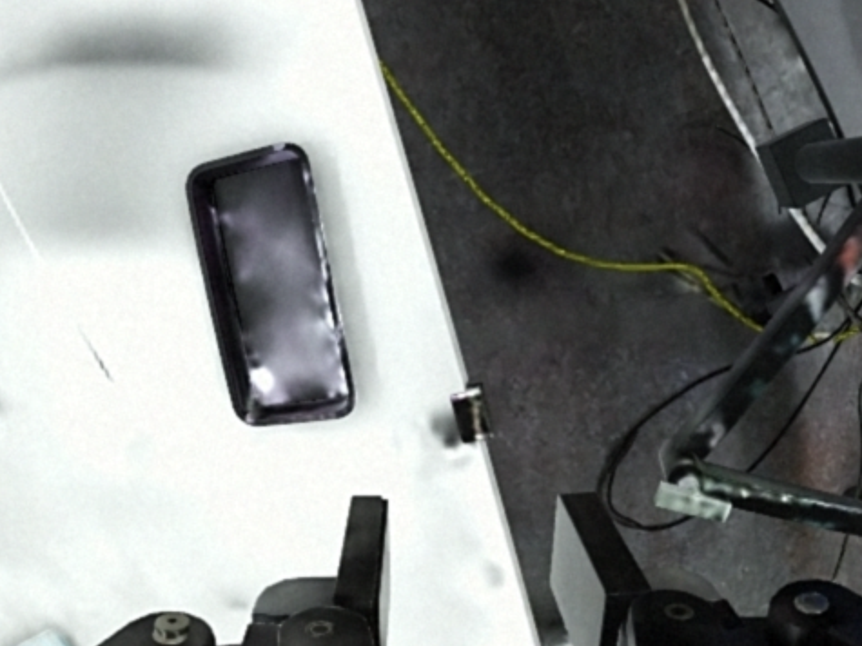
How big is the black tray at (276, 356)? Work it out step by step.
Real size ≈ 23.6 cm
Edge pixels: (242, 152), (297, 422)
Size in pixels = √((297 - 242)² + (422 - 152)²) = 276 px
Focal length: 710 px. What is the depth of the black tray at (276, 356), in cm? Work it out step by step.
Distance = focal length · real size / size in pixels = 710 · 23.6 / 276 = 60.7 cm
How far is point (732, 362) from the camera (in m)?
1.274
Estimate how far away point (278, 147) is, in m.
0.569
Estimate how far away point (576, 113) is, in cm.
128.3
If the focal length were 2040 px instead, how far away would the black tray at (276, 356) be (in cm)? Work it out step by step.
Distance = focal length · real size / size in pixels = 2040 · 23.6 / 276 = 174.4 cm
